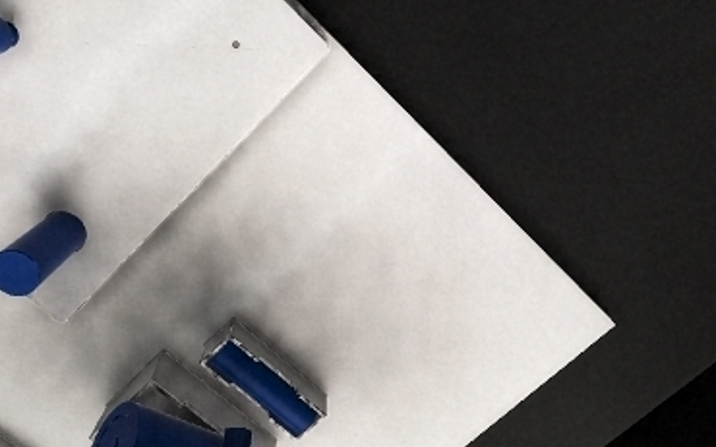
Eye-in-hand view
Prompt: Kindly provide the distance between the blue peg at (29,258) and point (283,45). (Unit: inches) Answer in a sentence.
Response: They're about 4.2 inches apart.

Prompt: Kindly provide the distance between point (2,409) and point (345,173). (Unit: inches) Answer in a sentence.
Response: They're about 7.2 inches apart.

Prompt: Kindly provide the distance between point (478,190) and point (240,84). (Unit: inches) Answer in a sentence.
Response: They're about 4.0 inches apart.

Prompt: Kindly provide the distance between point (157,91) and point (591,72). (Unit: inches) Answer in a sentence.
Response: They're about 6.4 inches apart.

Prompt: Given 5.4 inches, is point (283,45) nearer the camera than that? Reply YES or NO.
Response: NO

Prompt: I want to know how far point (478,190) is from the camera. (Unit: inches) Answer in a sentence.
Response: The depth is 9.1 inches.

